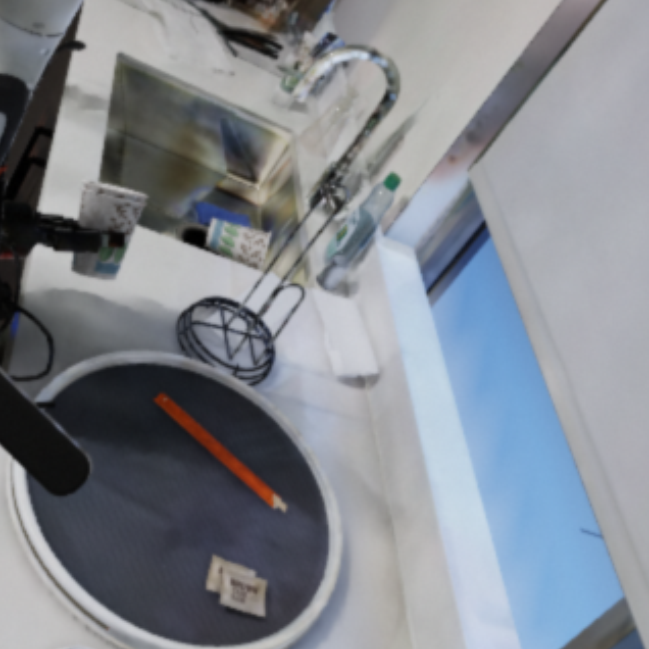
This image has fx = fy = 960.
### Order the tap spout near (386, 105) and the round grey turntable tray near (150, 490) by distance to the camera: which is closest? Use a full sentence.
Of the two, the tap spout near (386, 105) and the round grey turntable tray near (150, 490), the one nearest the camera is the round grey turntable tray.

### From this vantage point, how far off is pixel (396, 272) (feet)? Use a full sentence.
From where the picture was taken, pixel (396, 272) is about 5.9 feet away.

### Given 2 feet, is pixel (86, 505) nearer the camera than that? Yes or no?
No

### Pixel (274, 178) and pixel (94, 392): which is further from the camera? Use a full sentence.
When pixel (274, 178) and pixel (94, 392) are compared by camera distance, the farther is pixel (274, 178).

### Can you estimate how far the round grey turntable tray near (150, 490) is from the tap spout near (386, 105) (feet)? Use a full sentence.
The tap spout near (386, 105) and the round grey turntable tray near (150, 490) are 3.0 feet apart.

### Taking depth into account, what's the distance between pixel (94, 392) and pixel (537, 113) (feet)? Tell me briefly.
distance from pixel (94, 392) to pixel (537, 113) is roughly 2.8 feet

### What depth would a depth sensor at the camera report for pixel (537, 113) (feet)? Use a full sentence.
From the viewpoint of this photo, pixel (537, 113) is 5.3 feet away.

